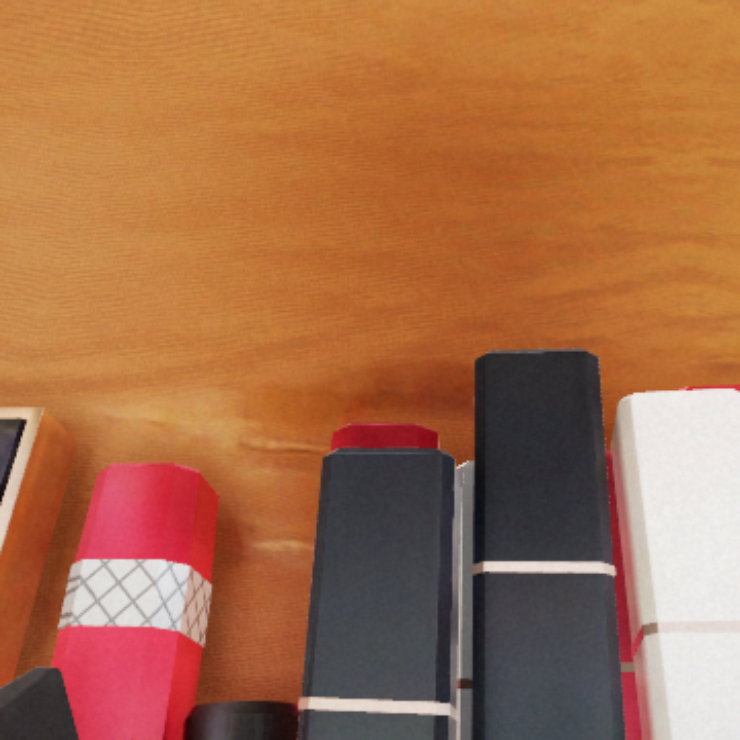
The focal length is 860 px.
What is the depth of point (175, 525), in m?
0.15
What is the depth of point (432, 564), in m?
0.12
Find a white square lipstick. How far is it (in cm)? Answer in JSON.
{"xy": [704, 588], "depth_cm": 12.1}
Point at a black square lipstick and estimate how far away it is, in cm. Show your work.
Position in the image: (562, 603)
Edge pixels: (473, 543), (612, 543)
Apparent span = 612 - 473 = 139 px
Actual span ≈ 2.0 cm
Depth = focal length * actual span / apparent span = 860 * 2.0 / 139 = 12.4 cm
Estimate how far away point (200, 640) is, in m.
0.16
